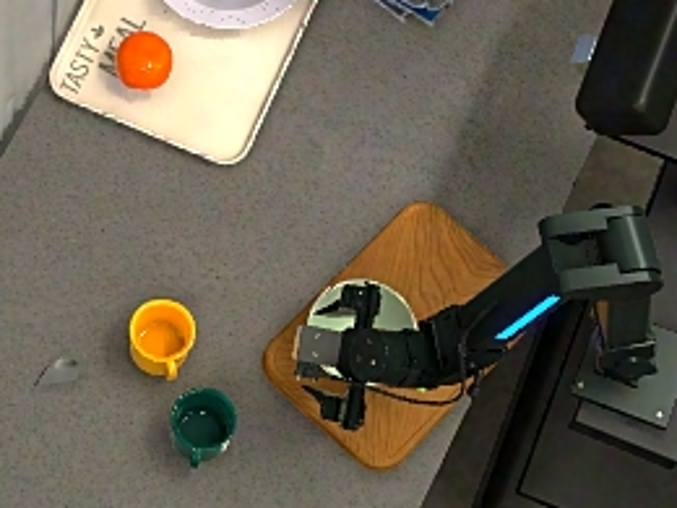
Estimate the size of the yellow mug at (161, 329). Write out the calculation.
Actual size ≈ 9.3 cm
Endpoints: (142, 369), (176, 302)
Apparent size = √((176 − 142)² + (369 − 302)²) = 75 px
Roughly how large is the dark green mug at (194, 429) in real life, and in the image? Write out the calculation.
Actual size ≈ 9.0 cm
Endpoints: (174, 450), (226, 398)
Apparent size = √((226 − 174)² + (450 − 398)²) = 74 px
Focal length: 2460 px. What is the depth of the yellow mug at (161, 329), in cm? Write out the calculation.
Distance = focal length × actual size ÷ apparent size = 2460 × 9.3 ÷ 75 = 305.0 cm
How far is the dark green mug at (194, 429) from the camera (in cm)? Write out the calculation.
Distance = focal length × actual size ÷ apparent size = 2460 × 9.0 ÷ 74 = 299.2 cm
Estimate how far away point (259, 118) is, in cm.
311.9
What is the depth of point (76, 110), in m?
3.12
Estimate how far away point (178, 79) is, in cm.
314.1
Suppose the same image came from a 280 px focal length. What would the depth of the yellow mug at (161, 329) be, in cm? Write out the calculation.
Distance = focal length × actual size ÷ apparent size = 280 × 9.3 ÷ 75 = 34.7 cm
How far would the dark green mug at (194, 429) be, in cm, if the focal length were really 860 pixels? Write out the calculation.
Distance = focal length × actual size ÷ apparent size = 860 × 9.0 ÷ 74 = 104.6 cm
